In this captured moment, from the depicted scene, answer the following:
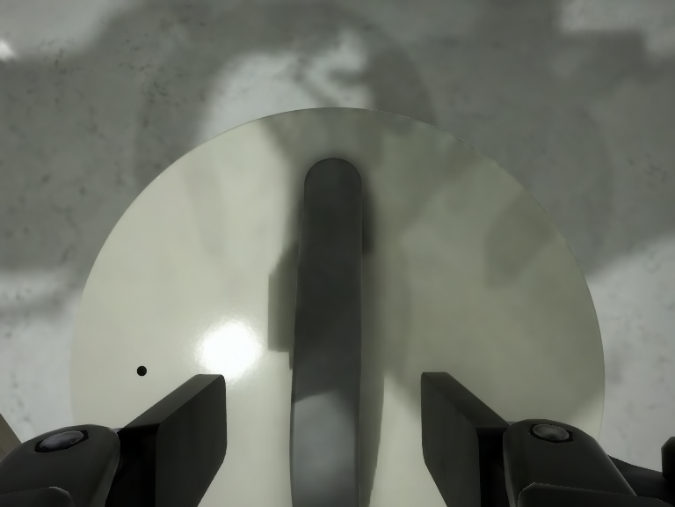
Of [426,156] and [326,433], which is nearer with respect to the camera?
[326,433]

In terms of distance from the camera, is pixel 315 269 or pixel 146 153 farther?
pixel 146 153

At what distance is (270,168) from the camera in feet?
0.48

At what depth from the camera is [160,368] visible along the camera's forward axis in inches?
5.69

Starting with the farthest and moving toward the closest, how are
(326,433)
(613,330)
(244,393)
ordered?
(613,330), (244,393), (326,433)

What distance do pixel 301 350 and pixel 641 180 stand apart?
27.5cm

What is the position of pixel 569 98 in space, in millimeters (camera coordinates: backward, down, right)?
(-265, -108, 161)

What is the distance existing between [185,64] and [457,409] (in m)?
0.29

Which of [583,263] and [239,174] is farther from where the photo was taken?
[583,263]

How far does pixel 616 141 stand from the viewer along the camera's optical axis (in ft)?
0.86

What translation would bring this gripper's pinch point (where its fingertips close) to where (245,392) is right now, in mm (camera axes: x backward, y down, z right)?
(-44, 11, -31)

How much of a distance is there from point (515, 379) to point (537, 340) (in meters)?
0.02

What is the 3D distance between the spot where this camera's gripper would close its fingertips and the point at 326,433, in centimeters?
1.8

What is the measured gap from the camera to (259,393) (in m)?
0.14

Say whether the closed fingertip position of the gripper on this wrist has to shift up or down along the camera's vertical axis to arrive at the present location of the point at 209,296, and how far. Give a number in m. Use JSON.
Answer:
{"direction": "up", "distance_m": 0.025}

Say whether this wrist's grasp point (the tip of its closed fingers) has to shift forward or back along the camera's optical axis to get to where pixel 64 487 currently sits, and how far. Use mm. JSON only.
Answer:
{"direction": "back", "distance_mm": 60}

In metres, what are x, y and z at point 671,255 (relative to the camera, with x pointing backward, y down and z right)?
(-0.258, 0.001, 0.226)

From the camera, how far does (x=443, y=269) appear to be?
143 mm

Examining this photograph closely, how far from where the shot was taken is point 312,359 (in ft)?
0.37

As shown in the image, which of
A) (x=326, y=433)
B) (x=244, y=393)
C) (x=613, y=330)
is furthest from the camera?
(x=613, y=330)

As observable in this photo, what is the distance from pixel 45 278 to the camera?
266mm

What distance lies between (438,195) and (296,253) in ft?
0.19

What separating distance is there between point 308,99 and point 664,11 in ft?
0.84

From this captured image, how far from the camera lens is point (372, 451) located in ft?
0.46

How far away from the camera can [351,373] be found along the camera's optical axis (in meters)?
0.11

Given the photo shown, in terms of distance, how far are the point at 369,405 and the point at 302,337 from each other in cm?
4.6

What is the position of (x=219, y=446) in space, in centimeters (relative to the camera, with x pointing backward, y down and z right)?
(-9.1, 4.6, -2.8)
